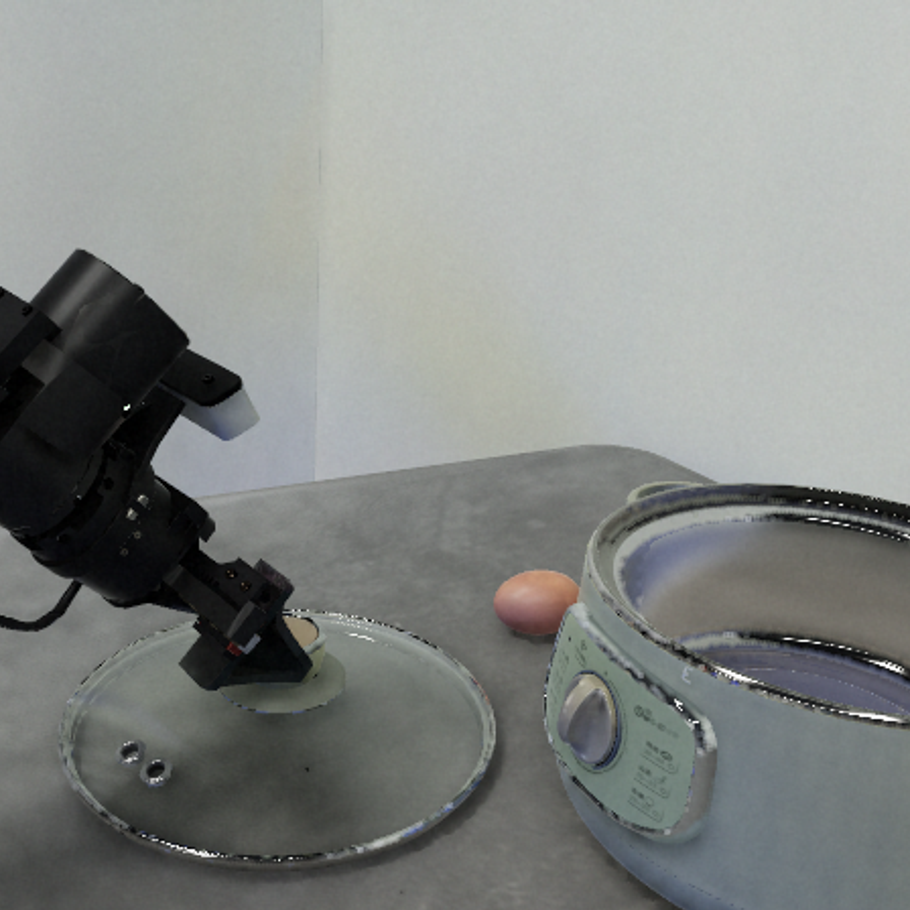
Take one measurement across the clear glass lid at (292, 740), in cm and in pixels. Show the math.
Physical span ≈ 23.2 cm
Edges: (57, 740), (495, 740)
Span in pixels = 495 - 57 = 438 px
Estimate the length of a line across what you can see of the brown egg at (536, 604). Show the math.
Physical span ≈ 4.2 cm
Edges: (536, 571), (536, 635)
Span in pixels = 635 - 571 = 64 px
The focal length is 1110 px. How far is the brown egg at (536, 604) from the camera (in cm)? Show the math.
Depth = focal length · physical span / span in pixels = 1110 · 4.2 / 64 = 72.8 cm
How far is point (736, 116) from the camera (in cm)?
92.5
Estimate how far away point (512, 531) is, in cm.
88.3
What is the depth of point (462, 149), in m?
1.275
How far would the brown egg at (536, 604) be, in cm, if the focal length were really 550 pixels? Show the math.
Depth = focal length · physical span / span in pixels = 550 · 4.2 / 64 = 36.1 cm
